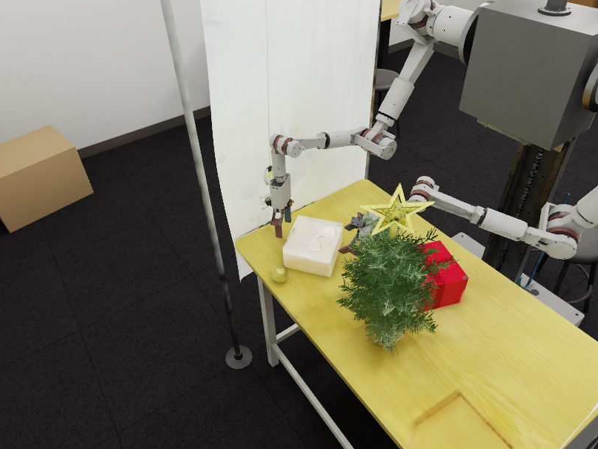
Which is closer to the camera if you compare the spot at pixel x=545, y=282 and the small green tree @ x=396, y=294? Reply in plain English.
The small green tree @ x=396, y=294 is closer.
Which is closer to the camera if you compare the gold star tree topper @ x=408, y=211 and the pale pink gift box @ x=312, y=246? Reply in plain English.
The gold star tree topper is closer.
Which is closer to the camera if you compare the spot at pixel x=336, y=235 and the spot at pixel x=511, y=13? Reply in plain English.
The spot at pixel x=511, y=13 is closer.
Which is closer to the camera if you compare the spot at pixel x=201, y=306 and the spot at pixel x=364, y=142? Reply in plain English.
The spot at pixel x=364, y=142 is closer.
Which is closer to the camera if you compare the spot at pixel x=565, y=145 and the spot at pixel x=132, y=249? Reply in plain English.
The spot at pixel x=565, y=145 is closer.
